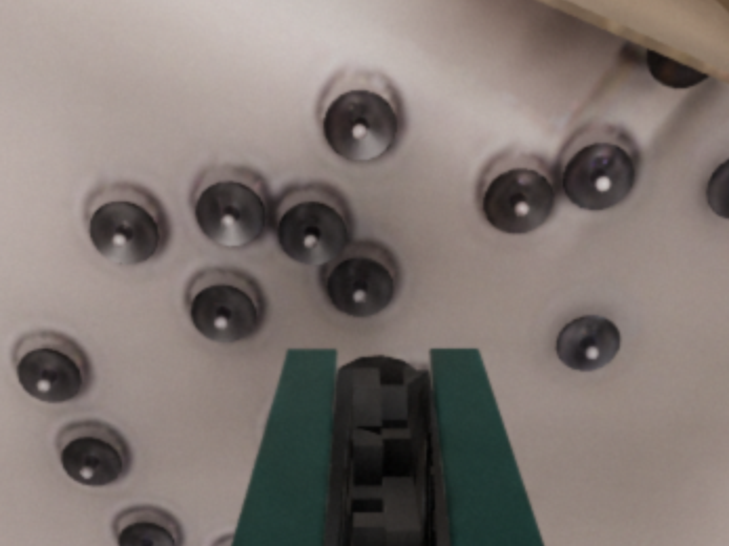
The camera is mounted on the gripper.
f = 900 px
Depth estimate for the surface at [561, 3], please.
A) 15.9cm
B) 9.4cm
B)
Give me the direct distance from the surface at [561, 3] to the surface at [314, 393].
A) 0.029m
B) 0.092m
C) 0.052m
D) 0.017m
C)
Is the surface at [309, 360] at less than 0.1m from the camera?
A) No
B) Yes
B)
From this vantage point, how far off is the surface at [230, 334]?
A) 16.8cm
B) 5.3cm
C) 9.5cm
A)
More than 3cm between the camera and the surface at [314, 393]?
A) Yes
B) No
A)
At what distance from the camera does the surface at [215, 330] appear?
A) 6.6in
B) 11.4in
A)
